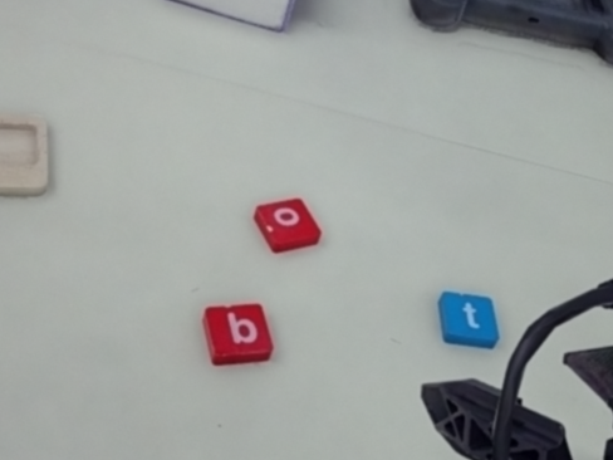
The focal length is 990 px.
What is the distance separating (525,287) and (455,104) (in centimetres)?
17.7

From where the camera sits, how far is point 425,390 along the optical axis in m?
0.404

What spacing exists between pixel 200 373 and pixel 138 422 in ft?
0.139

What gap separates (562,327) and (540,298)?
0.023m

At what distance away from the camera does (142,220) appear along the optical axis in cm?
58.7

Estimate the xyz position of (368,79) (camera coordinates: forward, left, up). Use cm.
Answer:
(73.5, -4.7, 11.3)

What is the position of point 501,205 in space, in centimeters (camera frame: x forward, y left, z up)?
(67.2, -13.4, 1.7)

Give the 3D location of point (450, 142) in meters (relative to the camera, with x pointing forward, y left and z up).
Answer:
(0.706, -0.104, 0.063)

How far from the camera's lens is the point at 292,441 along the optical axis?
1.671ft

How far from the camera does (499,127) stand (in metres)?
0.733

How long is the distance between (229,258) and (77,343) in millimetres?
103

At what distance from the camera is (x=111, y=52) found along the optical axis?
0.685 metres

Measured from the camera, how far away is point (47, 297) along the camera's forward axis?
1.756 ft

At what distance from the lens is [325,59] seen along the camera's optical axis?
0.739 metres

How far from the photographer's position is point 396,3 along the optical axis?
2.689 feet

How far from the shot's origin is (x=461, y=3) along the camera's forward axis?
78.8 centimetres

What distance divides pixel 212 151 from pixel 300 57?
0.134m
